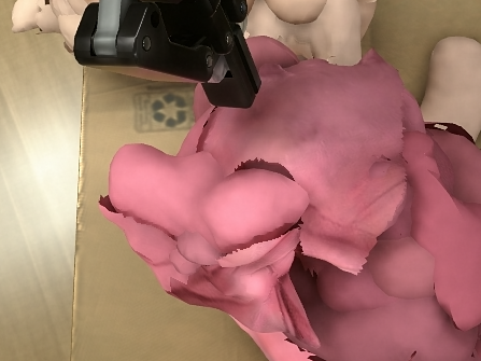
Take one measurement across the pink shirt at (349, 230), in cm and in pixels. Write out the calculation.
Physical size ~ 14.7 cm
Opposite edges: (240, 326), (465, 131)
Size in pixels = sqrt((465 - 240)**2 + (326 - 131)**2) = 298 px
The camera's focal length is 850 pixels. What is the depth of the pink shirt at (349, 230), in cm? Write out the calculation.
Depth = focal length * physical size / size in pixels = 850 * 14.7 / 298 = 41.9 cm
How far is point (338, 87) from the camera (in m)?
0.402
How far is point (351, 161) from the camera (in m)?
0.376
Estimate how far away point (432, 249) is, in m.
0.375
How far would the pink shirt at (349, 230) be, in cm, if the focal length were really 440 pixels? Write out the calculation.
Depth = focal length * physical size / size in pixels = 440 * 14.7 / 298 = 21.7 cm
